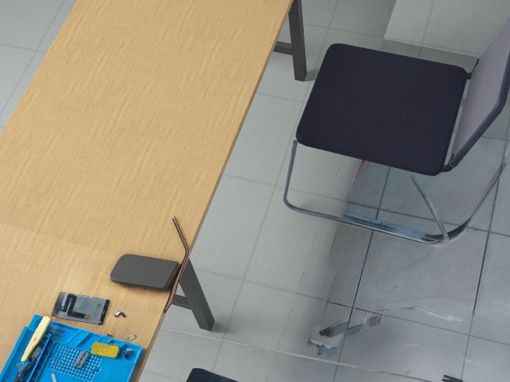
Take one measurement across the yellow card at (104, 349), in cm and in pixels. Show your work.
True size ~ 6.5 cm
Edge pixels: (91, 347), (117, 352)
Size in pixels = sqrt((117 - 91)**2 + (352 - 347)**2) = 26 px
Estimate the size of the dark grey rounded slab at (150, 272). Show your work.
True size ~ 15.7 cm
Edge pixels: (113, 266), (172, 276)
Size in pixels = sqrt((172 - 113)**2 + (276 - 266)**2) = 60 px
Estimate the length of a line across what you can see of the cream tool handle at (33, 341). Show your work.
True size ~ 11.9 cm
Edge pixels: (23, 361), (47, 317)
Size in pixels = sqrt((47 - 23)**2 + (361 - 317)**2) = 50 px
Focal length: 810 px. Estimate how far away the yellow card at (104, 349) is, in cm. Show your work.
Depth = focal length * true size / size in pixels = 810 * 6.5 / 26 = 202.5 cm
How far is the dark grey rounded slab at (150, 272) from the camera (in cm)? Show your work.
Depth = focal length * true size / size in pixels = 810 * 15.7 / 60 = 211.9 cm
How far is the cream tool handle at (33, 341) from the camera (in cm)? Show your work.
Depth = focal length * true size / size in pixels = 810 * 11.9 / 50 = 192.8 cm
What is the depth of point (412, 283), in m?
2.79
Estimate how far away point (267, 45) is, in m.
2.42
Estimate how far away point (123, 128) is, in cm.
229.9
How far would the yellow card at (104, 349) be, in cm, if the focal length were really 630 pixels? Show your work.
Depth = focal length * true size / size in pixels = 630 * 6.5 / 26 = 157.5 cm
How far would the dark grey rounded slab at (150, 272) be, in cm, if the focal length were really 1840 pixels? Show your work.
Depth = focal length * true size / size in pixels = 1840 * 15.7 / 60 = 481.5 cm
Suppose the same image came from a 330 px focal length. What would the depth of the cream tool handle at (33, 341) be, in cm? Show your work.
Depth = focal length * true size / size in pixels = 330 * 11.9 / 50 = 78.5 cm
